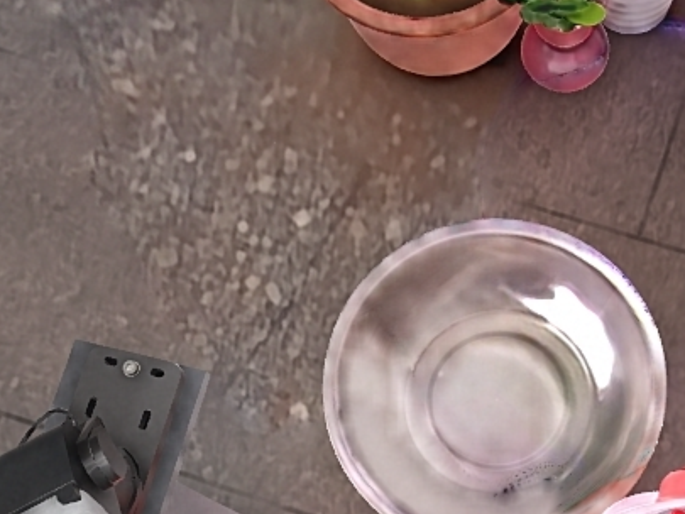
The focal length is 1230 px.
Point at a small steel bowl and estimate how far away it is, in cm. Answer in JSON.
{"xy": [479, 359], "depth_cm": 133.2}
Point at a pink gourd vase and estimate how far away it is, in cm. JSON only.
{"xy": [564, 14], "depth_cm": 118.5}
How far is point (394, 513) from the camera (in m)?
1.208
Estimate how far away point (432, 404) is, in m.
1.322
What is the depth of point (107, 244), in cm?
138.8
